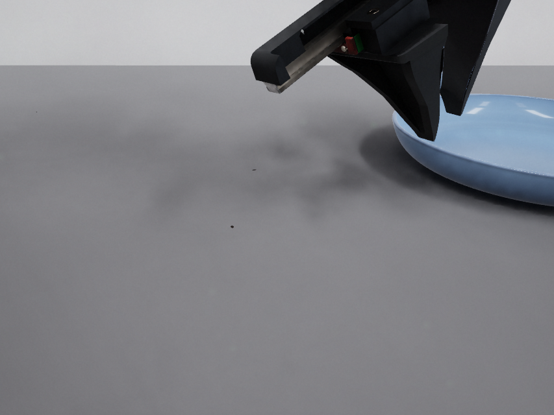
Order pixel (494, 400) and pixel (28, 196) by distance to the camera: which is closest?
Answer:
pixel (494, 400)
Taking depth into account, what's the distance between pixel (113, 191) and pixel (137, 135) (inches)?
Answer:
4.4
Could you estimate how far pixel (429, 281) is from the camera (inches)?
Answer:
7.6
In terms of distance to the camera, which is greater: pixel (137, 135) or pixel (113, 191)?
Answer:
pixel (137, 135)
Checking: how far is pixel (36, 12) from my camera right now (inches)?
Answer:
25.2
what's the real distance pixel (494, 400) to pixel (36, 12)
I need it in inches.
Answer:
28.8
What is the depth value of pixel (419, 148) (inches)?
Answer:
11.0
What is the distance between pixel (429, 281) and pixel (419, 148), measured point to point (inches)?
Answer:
4.5
